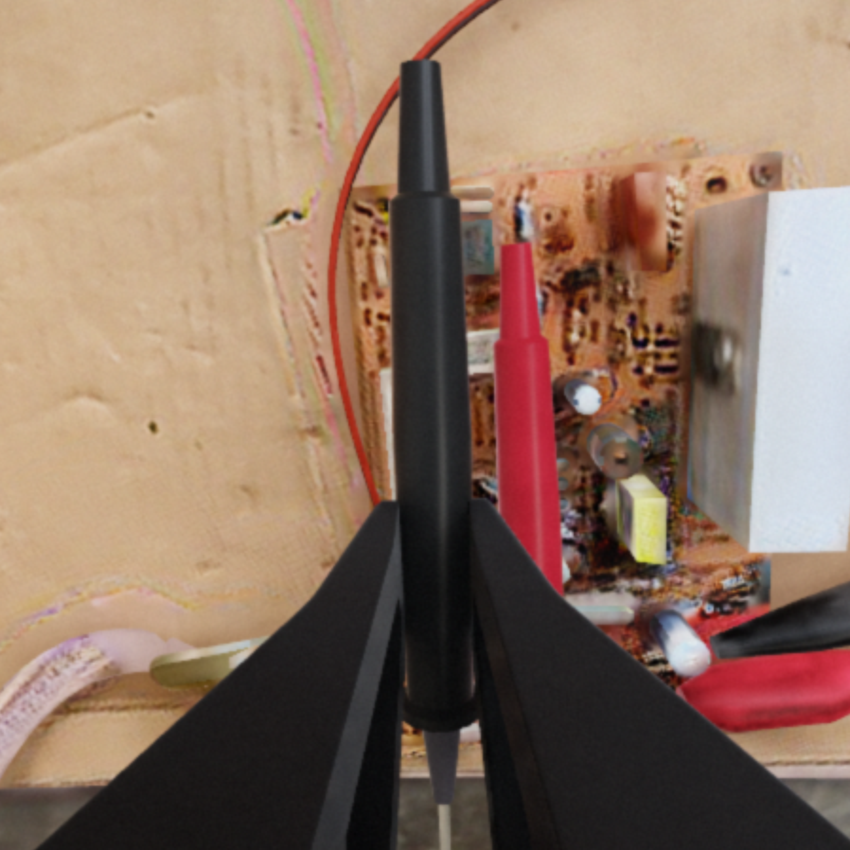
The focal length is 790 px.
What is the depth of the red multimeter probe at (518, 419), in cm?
13.6
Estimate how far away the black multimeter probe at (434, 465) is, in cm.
11.0
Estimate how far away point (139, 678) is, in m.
0.170
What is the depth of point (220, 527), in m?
0.159
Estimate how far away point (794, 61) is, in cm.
13.3
